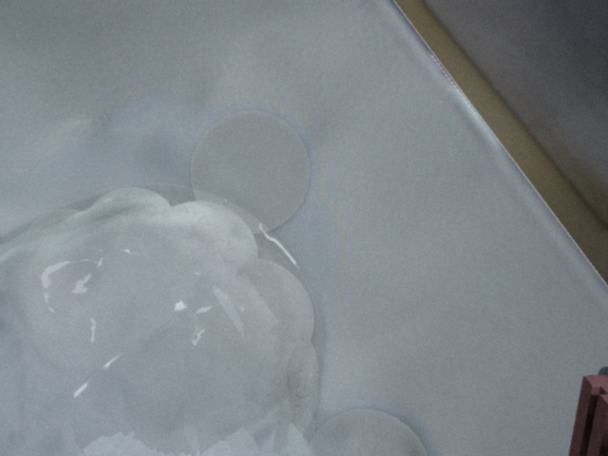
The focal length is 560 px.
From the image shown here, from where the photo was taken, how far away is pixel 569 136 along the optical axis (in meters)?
0.724

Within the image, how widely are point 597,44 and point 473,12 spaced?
282mm

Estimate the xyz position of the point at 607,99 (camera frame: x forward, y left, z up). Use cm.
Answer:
(53.1, -28.9, 12.2)

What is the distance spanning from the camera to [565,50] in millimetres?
538

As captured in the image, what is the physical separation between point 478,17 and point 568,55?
0.679 ft

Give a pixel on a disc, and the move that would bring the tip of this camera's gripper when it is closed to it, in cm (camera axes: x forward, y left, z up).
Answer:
(257, 142), offset (14.8, 1.6, 6.1)

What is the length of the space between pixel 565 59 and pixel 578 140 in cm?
18.1

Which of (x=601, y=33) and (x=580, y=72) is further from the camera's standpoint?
(x=580, y=72)

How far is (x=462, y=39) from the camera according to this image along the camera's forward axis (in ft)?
2.875

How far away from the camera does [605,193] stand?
760 mm

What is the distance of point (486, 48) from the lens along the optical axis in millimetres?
785

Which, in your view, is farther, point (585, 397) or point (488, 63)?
point (488, 63)

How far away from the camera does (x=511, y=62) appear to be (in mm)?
724

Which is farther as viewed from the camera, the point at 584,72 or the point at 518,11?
the point at 518,11

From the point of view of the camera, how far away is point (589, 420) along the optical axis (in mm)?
73

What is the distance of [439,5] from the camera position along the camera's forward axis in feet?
2.800

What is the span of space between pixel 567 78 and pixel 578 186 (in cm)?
33.9

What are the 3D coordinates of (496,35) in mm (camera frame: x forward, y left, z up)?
(702, -242, 242)
